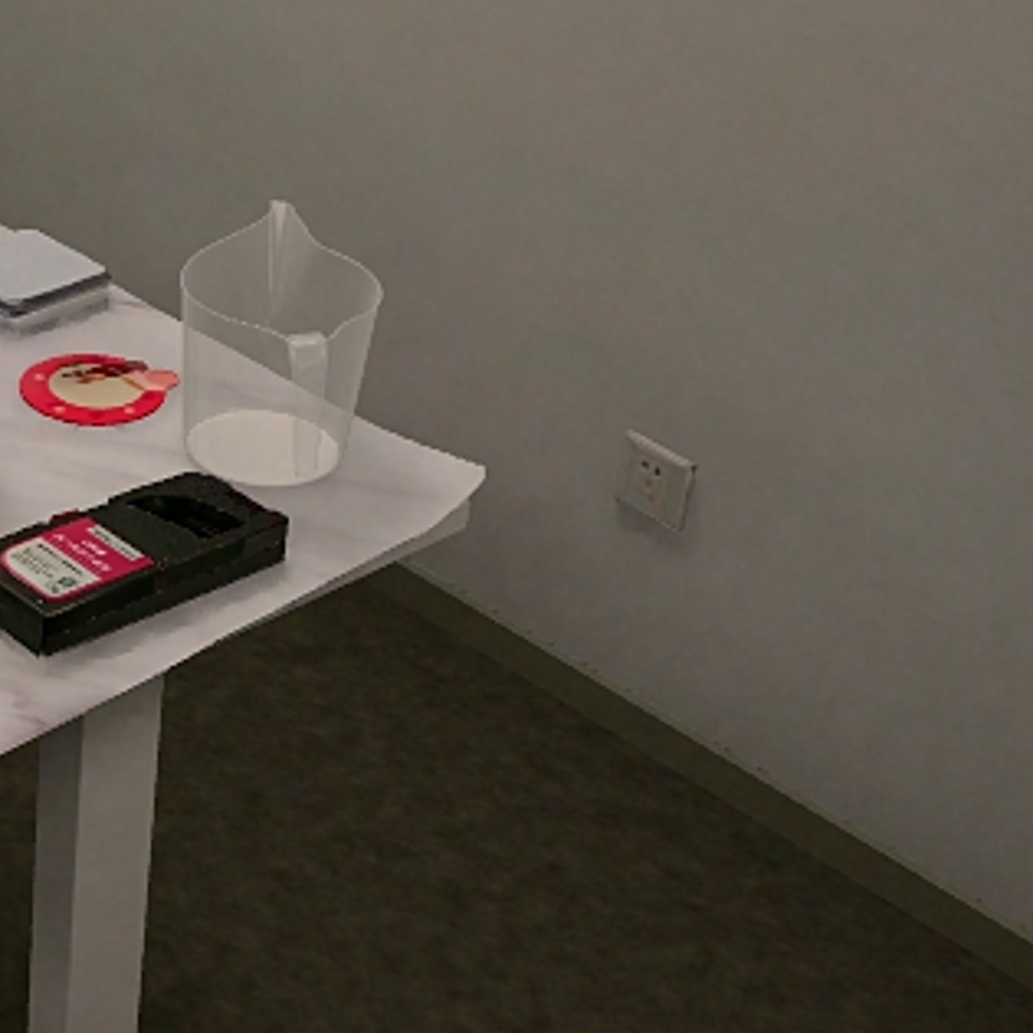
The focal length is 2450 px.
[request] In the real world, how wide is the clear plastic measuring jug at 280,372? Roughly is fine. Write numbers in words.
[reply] Fourteen centimetres.
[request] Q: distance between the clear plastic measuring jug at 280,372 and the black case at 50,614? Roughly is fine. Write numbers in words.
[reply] Twenty-eight centimetres.
